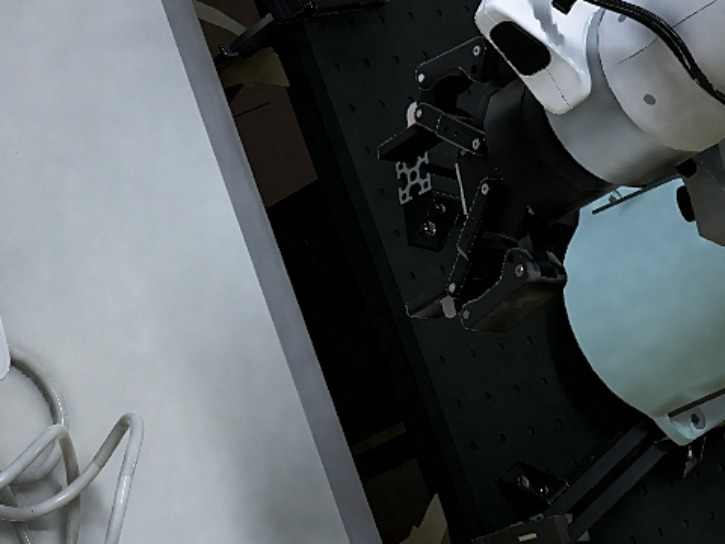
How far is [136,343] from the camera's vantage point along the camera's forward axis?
1956 millimetres

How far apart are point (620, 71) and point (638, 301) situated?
576 mm

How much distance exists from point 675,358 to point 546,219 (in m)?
0.491

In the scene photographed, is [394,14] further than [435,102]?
Yes

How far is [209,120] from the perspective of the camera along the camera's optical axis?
6.795ft

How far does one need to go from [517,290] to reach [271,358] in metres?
0.436

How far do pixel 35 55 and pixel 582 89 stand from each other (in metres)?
0.547

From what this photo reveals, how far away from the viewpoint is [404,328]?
2087 mm

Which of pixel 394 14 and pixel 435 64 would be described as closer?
pixel 435 64

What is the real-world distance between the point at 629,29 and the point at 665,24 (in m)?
0.038

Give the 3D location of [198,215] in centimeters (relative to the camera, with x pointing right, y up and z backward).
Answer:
(-10.5, 3.6, -203.3)

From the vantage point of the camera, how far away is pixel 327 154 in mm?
2118

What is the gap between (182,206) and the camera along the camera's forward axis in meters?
2.025

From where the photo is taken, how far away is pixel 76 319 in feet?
6.331

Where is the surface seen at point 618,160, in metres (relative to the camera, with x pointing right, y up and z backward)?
(0.126, 0.055, -1.557)

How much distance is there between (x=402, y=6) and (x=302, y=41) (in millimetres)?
103

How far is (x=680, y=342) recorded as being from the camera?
2085 millimetres

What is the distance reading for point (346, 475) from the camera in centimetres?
204.0

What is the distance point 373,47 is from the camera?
7.061 feet

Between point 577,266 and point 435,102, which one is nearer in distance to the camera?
point 435,102

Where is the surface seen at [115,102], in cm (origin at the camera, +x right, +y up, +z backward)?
(-15.8, 10.9, -201.9)
